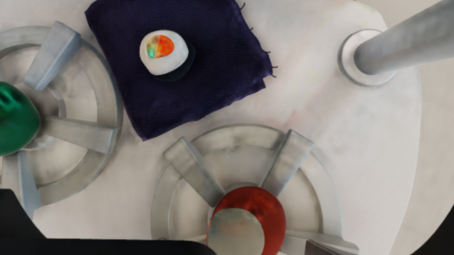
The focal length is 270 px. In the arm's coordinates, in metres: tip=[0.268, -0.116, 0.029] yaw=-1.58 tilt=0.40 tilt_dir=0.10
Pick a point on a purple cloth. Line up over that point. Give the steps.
Purple cloth: pixel (206, 0)
Going straight down, the gripper lands at: (237, 235)
Gap right in the image ≈ -0.027 m
Gap up in the image ≈ 0.151 m
Image right, in the arm's axes = (cos(yaw), sin(yaw)) = (cos(-1.58), sin(-1.58)) = (-0.009, -1.000)
Image up, in the arm's axes = (-sin(yaw), cos(yaw)) = (1.000, -0.009)
Move = gap right × image right + gap up × image up = -0.027 × (-0.009, -1.000) + 0.151 × (1.000, -0.009) = (0.151, 0.026) m
New position = tip + move = (0.268, -0.116) + (0.151, 0.026) = (0.419, -0.090) m
Distance to move = √(0.151² + 0.026²) = 0.153 m
Lined up before the move (within 0.02 m)? 0.153 ≥ 0.02, so no
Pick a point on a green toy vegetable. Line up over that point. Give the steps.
Green toy vegetable: pixel (1, 124)
Going straight down, the gripper lands at: (237, 235)
Gap right in the image ≈ -0.137 m
Gap up in the image ≈ 0.063 m
Image right, in the arm's axes = (cos(yaw), sin(yaw)) = (cos(-1.58), sin(-1.58)) = (-0.009, -1.000)
Image up, in the arm's axes = (-sin(yaw), cos(yaw)) = (1.000, -0.009)
Move = gap right × image right + gap up × image up = -0.137 × (-0.009, -1.000) + 0.063 × (1.000, -0.009) = (0.064, 0.136) m
New position = tip + move = (0.268, -0.116) + (0.064, 0.136) = (0.332, 0.020) m
Distance to move = √(0.064² + 0.136²) = 0.150 m
Lined up before the move (within 0.02 m)? 0.150 ≥ 0.02, so no
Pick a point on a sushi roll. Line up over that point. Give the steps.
Sushi roll: pixel (169, 65)
Going straight down, the gripper lands at: (237, 235)
Gap right in the image ≈ -0.044 m
Gap up in the image ≈ 0.100 m
Image right, in the arm's axes = (cos(yaw), sin(yaw)) = (cos(-1.58), sin(-1.58)) = (-0.009, -1.000)
Image up, in the arm's axes = (-sin(yaw), cos(yaw)) = (1.000, -0.009)
Move = gap right × image right + gap up × image up = -0.044 × (-0.009, -1.000) + 0.100 × (1.000, -0.009) = (0.100, 0.043) m
New position = tip + move = (0.268, -0.116) + (0.100, 0.043) = (0.368, -0.073) m
Distance to move = √(0.100² + 0.043²) = 0.109 m
Lined up before the move (within 0.02 m)? 0.109 ≥ 0.02, so no
